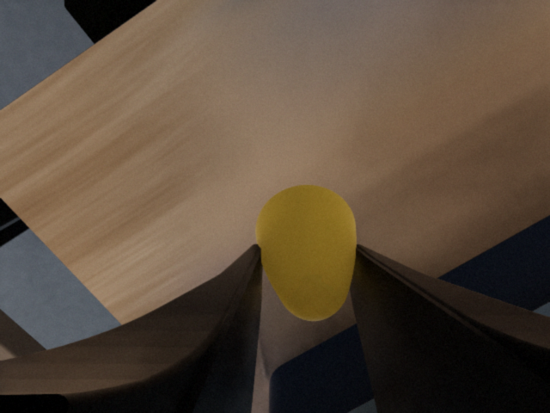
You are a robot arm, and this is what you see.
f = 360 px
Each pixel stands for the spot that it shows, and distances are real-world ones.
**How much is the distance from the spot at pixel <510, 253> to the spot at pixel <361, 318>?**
12.7cm

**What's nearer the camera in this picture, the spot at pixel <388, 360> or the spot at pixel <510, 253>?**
the spot at pixel <388, 360>

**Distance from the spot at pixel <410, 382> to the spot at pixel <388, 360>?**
1.2cm

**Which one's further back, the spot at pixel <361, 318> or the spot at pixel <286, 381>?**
the spot at pixel <286, 381>

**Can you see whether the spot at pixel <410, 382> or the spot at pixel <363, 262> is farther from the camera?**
the spot at pixel <363, 262>

